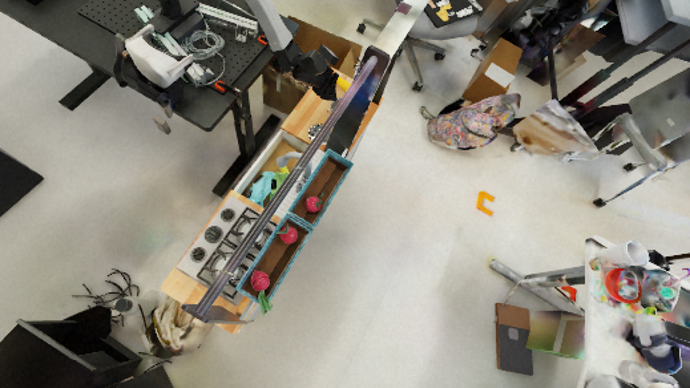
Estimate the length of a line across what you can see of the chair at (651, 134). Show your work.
True span ≈ 42.7 cm
Opposite edges: (633, 98), (667, 167)
Span in the image = √((667 − 633)² + (167 − 98)²) = 77 px
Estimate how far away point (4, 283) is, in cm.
136.3
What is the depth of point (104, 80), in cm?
177.1
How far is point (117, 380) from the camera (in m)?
1.206
